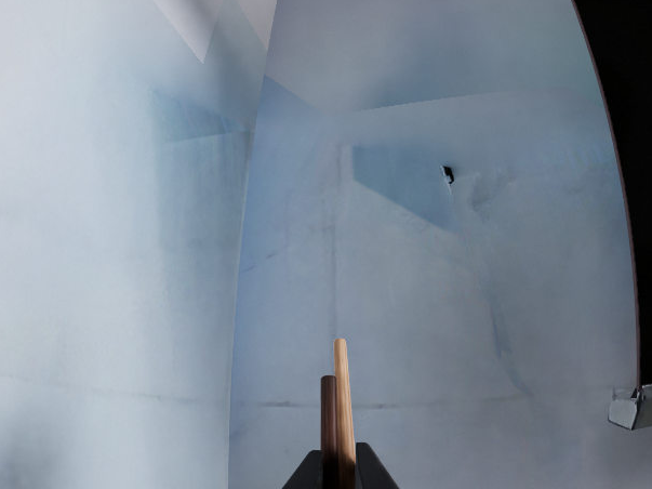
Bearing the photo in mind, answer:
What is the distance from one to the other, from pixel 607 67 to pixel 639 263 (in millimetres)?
110

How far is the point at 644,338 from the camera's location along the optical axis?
0.569 feet

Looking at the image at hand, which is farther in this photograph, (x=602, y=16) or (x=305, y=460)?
(x=602, y=16)

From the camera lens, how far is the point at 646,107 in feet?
0.590

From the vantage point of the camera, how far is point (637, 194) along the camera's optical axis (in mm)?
180

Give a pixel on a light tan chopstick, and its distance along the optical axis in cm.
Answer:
(342, 359), 11.7 cm

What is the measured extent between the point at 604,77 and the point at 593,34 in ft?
0.095

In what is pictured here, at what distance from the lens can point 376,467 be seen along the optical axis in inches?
3.21

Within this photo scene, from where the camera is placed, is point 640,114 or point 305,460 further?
point 640,114

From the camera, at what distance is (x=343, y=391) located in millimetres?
112

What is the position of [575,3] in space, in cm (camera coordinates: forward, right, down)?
(19.5, 14.8, -14.4)

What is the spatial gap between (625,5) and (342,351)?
10.11 inches

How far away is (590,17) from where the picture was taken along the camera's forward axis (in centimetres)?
19.2

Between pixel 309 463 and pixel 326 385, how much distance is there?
0.025 meters

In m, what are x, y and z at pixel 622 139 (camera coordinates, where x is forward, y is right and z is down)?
(0.184, 0.158, -0.056)

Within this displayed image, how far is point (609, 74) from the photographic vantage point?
18.8 centimetres

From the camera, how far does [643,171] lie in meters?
0.179
